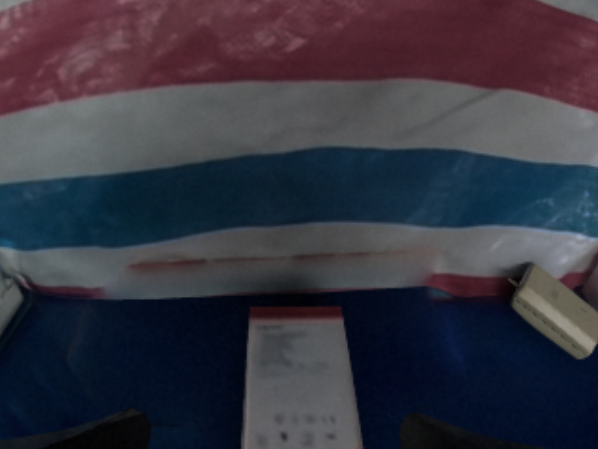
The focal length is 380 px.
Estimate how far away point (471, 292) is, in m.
0.349
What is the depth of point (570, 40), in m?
0.180
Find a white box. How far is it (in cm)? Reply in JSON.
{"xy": [290, 423], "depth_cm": 21.3}
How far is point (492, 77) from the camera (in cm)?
20.8
